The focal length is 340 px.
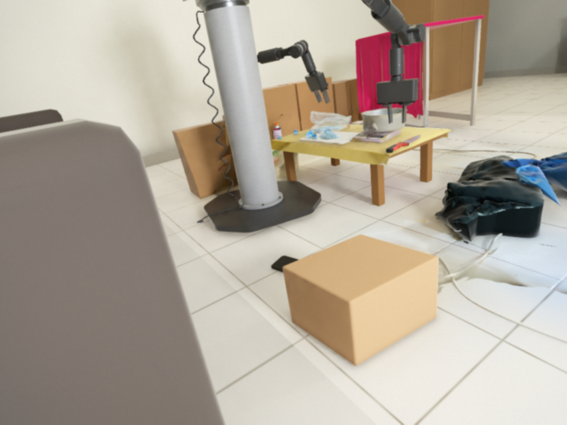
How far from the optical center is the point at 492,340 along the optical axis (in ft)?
2.436

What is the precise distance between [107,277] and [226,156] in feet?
5.260

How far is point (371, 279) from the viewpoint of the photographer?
71.9cm

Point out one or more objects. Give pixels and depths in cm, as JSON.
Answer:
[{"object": "white cutting board", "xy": [343, 137], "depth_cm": 164.9}, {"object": "small carton", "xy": [385, 295], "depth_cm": 70.9}]

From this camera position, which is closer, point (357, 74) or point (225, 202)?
point (225, 202)

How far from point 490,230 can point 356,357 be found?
0.706 meters

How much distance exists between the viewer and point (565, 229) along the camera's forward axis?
1100mm

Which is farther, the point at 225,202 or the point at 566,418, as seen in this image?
the point at 225,202

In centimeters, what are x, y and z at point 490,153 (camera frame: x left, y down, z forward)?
(-114.4, -32.9, 190.9)

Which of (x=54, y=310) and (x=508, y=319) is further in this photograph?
(x=508, y=319)

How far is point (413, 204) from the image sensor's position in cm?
144.1

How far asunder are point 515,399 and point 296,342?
17.13 inches

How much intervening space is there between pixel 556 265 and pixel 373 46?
2183mm

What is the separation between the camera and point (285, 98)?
9.348ft

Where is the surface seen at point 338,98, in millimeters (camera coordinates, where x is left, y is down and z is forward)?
(-505, -1047, 3161)

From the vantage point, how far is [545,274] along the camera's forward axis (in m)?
0.915

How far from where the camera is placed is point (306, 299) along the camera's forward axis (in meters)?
0.785

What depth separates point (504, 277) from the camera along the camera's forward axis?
0.929 meters
